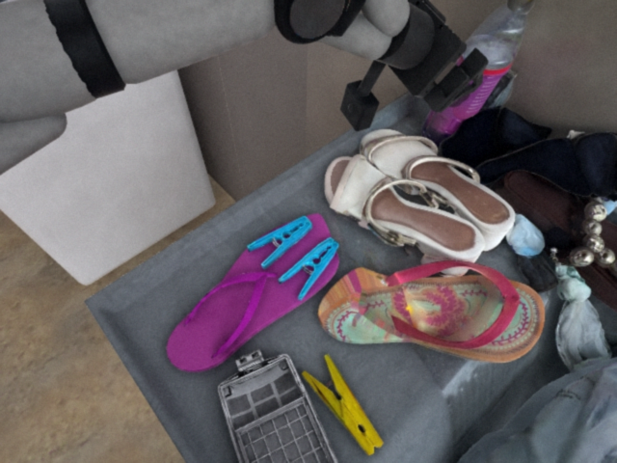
[request] From the camera's point of view, is the knotted translucent bag at (581, 333) or the grey plastic grid at (274, 404) farther away?
[reply] knotted translucent bag
[request] The white sandal at (353, 203) is how far from the purple flip flop at (222, 331) in centimetres?
[reply] 22.2
[request] Checking: how far is the white sandal at (353, 203) from my camera right now in centimetres?
[reply] 49.6
[request] What's the depth to the surface at (385, 333) in centimetres?
[reply] 42.4
[request] How far is the pink strapped flip flop at (466, 327) away from the knotted translucent bag at (581, 333) in centimetres?
[reply] 17.4
[request] depth of the pink strapped flip flop at (466, 327)
I need it in centimetres.
[reply] 42.8
[request] How far are the grey plastic grid at (274, 404) and the surface at (536, 194) from each other in centimetres?
[reply] 40.7
